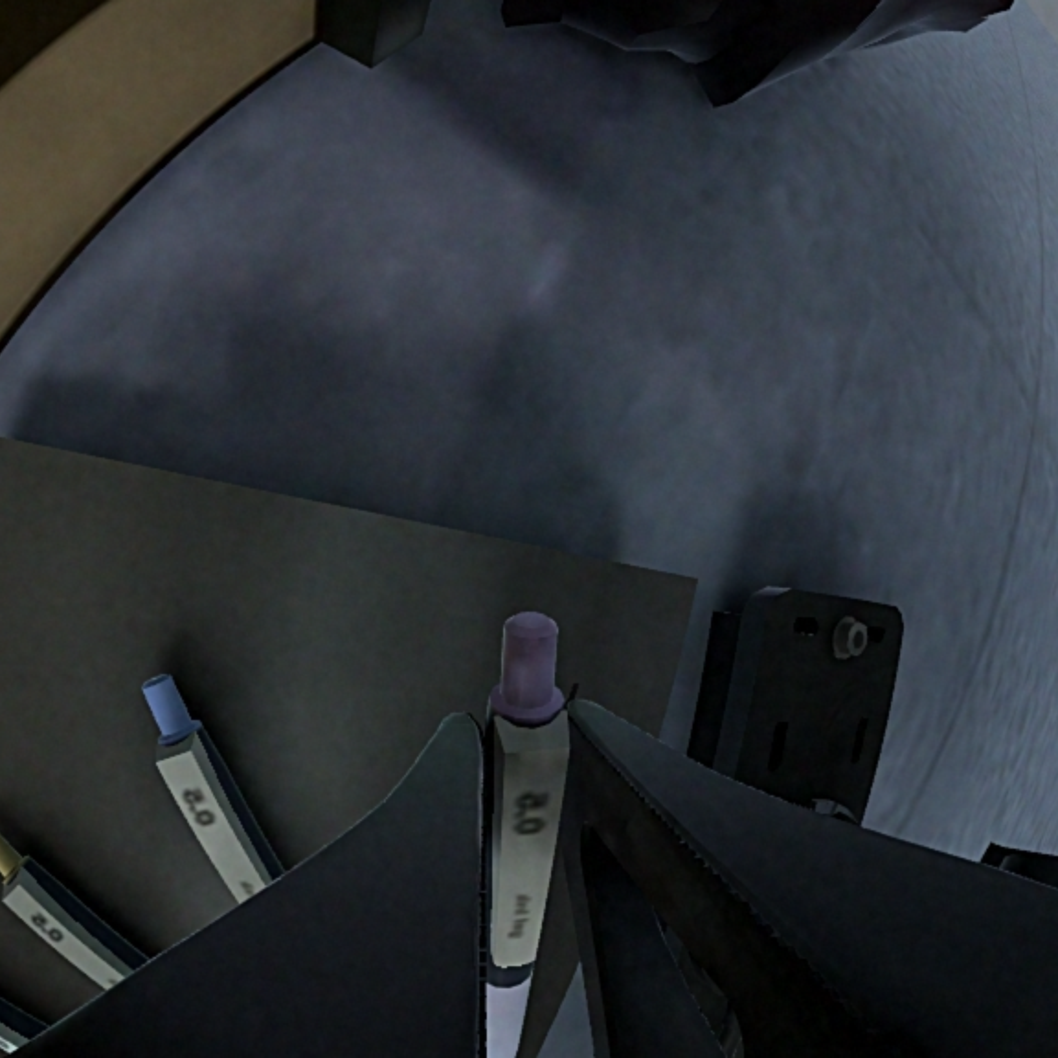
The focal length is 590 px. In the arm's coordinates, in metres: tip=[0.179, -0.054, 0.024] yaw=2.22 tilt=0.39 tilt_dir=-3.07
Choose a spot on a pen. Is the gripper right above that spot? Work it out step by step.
Pen: at (191, 754)
Where the gripper would land: (466, 689)
Offset right in the picture ≈ -0.051 m
Offset up in the picture ≈ -0.008 m
Picture right, in the arm's axes = (cos(yaw), sin(yaw)) = (cos(2.22), sin(2.22)) = (-0.605, 0.797)
Picture up, in the arm's axes = (-sin(yaw), cos(yaw)) = (-0.797, -0.605)
Move = offset right × picture right + offset up × picture up = -0.051 × (-0.605, 0.797) + (-0.008) × (-0.797, -0.605) = (0.037, -0.036) m
Goal = tip + move = (0.179, -0.054) + (0.037, -0.036) = (0.216, -0.090) m
Length of the move = √(0.037² + (-0.036)²) = 0.052 m
Lined up (within 0.02 m)? 0.052 ≥ 0.02, so no
